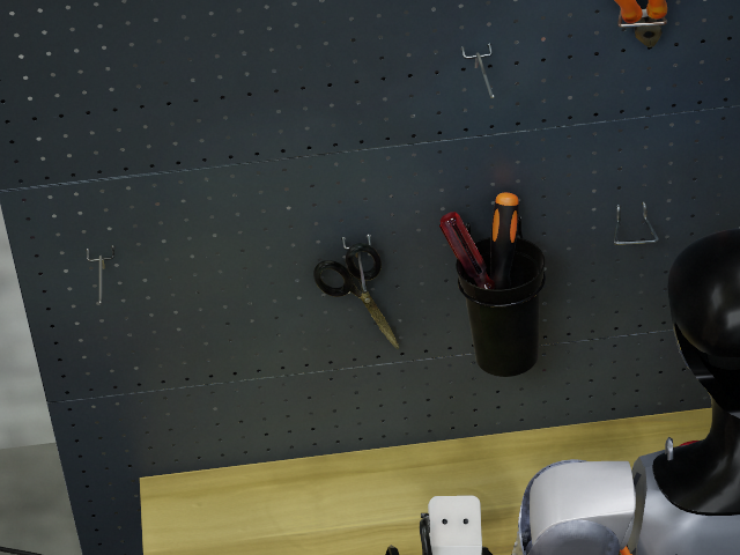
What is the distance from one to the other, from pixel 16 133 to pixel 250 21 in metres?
0.249

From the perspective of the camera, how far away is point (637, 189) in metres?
2.314

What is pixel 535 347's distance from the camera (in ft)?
7.610

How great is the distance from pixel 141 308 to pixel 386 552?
34.6cm

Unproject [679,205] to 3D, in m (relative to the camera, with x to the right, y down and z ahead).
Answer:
(0.307, -0.072, 2.336)

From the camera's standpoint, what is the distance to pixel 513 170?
7.477 ft

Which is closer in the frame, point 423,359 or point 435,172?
point 435,172

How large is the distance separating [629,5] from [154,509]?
787mm

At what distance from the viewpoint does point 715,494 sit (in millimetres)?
1817

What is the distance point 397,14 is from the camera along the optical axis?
2127mm

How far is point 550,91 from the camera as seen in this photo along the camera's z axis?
7.260 ft

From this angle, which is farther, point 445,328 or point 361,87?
point 445,328

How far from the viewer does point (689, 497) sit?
1823 millimetres

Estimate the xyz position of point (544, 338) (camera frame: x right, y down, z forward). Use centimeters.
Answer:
(18.2, 6.4, 246.0)

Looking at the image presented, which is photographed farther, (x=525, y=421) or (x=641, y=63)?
(x=525, y=421)

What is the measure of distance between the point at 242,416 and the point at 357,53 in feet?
1.641

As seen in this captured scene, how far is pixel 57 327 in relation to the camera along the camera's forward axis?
2365 millimetres
